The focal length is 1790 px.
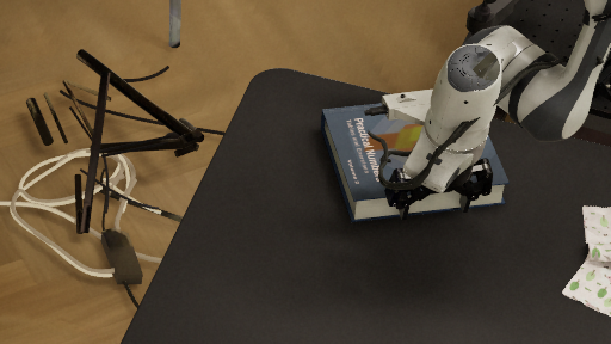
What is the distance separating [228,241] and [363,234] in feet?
0.642

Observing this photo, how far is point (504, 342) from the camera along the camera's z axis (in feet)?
8.066

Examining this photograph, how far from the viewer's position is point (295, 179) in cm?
266.4

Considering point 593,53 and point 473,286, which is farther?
point 473,286

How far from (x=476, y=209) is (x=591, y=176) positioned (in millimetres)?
197

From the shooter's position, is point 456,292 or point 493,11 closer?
point 456,292

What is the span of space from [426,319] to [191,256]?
13.57 inches

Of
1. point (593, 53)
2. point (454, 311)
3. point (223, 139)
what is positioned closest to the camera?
point (593, 53)

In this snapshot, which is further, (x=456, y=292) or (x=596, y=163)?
(x=596, y=163)

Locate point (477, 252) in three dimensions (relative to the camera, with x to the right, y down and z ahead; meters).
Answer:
(0.248, 0.116, 2.578)

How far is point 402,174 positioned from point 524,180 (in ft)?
0.856

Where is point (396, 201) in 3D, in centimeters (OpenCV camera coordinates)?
(12.9, 4.1, 254.3)

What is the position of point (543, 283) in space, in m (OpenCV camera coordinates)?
(0.337, 0.158, 2.542)

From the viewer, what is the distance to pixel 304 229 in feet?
8.499

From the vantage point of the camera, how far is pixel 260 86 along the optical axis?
2.810 metres

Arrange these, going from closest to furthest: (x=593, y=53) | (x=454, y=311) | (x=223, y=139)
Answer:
(x=593, y=53) → (x=454, y=311) → (x=223, y=139)

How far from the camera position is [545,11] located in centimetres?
295.8

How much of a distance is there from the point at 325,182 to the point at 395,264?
190 millimetres

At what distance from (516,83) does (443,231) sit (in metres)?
0.329

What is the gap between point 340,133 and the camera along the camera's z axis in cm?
268.0

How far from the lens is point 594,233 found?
261.8 cm

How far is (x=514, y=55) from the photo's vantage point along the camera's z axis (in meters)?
2.385

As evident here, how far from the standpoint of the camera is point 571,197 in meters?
2.672
